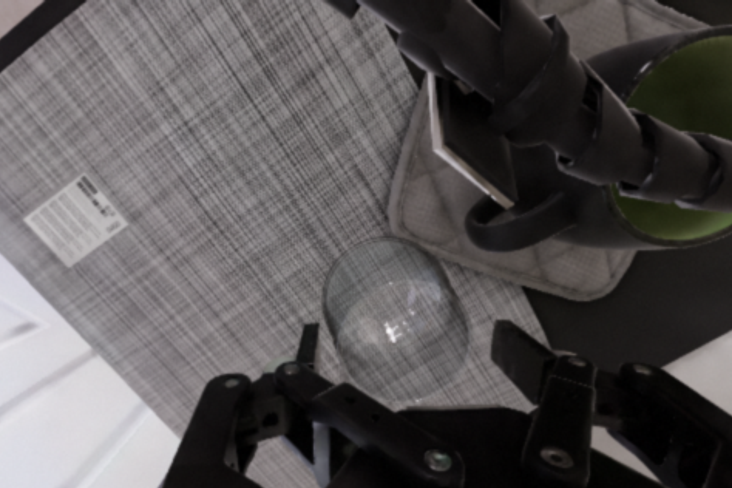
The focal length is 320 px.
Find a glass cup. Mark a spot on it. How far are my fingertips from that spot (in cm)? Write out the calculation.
Where the fingertips would meet: pixel (401, 328), depth ≈ 17.1 cm
Glass cup: pixel (405, 314), depth ≈ 26.1 cm
Forward = object depth − fingertip depth = 26.1 − 17.1 = 9.0 cm
Right of the fingertips ≈ 1.7 cm
Down from the fingertips ≈ 0.3 cm
Total distance = √(forward² + right² + down²) = √(9.0² + 1.7² + 0.3²) = 9.2 cm
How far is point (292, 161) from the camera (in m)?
0.24
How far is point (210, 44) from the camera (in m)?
0.22
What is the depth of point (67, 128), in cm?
23.0
